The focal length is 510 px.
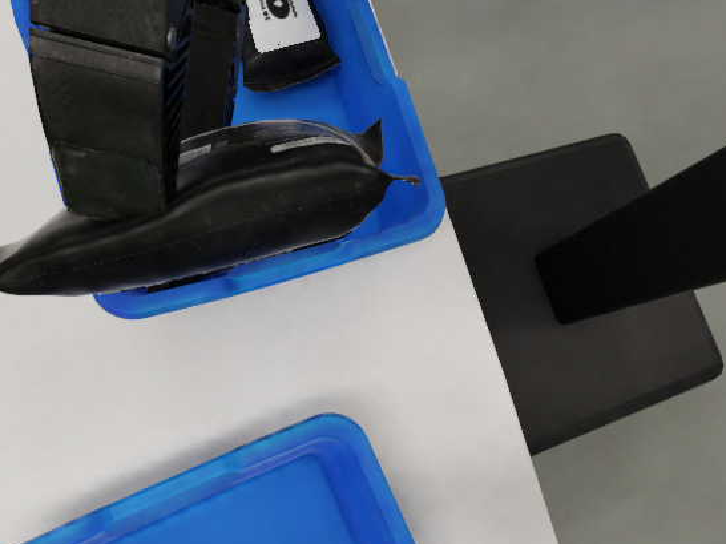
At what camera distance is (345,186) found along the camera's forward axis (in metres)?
0.137

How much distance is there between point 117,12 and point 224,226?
5.2 centimetres

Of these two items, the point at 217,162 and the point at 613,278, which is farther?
the point at 613,278

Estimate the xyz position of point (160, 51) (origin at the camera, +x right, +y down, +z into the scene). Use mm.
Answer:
(-42, -46, 108)

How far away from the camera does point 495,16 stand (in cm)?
148.7

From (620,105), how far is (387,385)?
1.429 meters

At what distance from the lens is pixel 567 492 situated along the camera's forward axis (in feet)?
3.851

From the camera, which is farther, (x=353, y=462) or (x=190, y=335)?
(x=190, y=335)

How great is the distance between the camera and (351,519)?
0.349 m

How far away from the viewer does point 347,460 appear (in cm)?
31.8

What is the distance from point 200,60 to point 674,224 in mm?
665

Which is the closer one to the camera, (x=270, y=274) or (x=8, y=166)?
(x=270, y=274)

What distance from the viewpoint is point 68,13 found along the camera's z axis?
0.105m

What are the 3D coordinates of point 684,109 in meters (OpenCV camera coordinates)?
(0.948, -0.475, 1.537)

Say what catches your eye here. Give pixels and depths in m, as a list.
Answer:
- black package [274,180]: 0.133 m

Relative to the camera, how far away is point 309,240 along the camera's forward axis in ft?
0.485

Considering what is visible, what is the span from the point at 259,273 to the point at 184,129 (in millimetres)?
142

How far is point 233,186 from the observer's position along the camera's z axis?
133mm
